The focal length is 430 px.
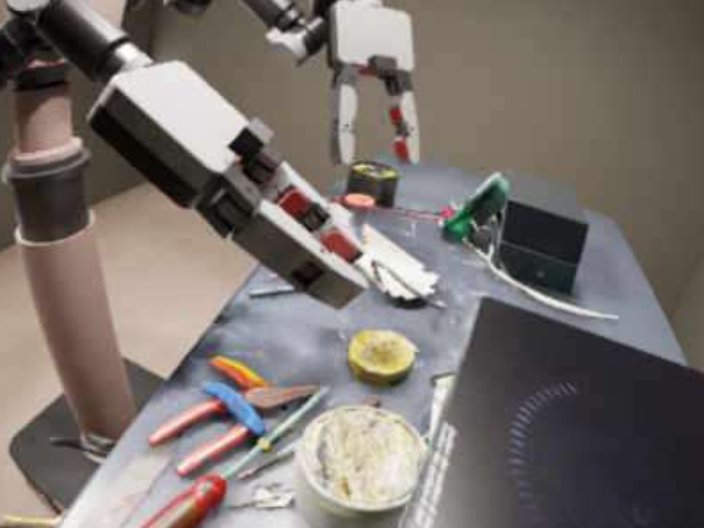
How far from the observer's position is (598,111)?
1760 mm

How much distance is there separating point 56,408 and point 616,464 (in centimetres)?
127.1

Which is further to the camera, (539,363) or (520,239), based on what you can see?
(520,239)

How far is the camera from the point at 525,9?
1.69m

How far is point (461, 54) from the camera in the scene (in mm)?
1909

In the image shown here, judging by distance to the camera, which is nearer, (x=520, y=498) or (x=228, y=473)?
(x=520, y=498)

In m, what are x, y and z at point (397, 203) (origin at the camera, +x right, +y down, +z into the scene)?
(0.095, -0.128, 0.901)

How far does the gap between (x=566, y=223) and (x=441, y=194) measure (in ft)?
1.37

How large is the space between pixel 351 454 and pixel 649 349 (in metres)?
0.54

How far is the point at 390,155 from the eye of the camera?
1.24m

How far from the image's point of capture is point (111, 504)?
266 millimetres

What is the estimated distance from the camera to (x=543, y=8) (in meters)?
1.66

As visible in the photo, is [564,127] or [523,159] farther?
[523,159]

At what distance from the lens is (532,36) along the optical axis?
1738 millimetres

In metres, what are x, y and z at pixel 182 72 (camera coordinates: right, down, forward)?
(-0.160, -0.179, 0.355)

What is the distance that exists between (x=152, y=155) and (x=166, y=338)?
1.56 m

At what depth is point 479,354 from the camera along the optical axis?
306 millimetres
